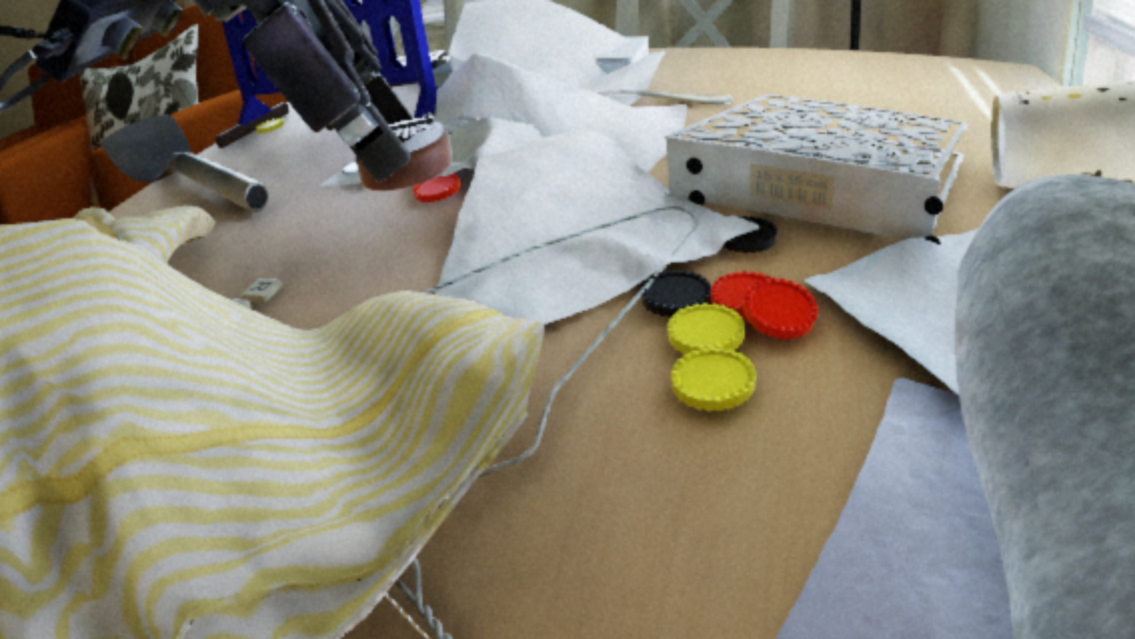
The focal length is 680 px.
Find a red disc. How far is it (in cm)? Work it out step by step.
Position in the image: (785, 309)
Edges: (744, 296), (815, 320)
Span in the image = √((815 - 744)² + (320 - 296)²) = 75 px
Actual span ≈ 3.2 cm
Distance = focal length · actual span / span in the image = 680 · 3.2 / 75 = 29.0 cm
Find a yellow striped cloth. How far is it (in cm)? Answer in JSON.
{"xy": [97, 547], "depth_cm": 11.4}
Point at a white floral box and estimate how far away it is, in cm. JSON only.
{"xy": [793, 187], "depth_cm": 35.9}
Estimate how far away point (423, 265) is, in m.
0.355
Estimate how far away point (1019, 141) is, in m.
0.362
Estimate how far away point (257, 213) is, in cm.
44.0
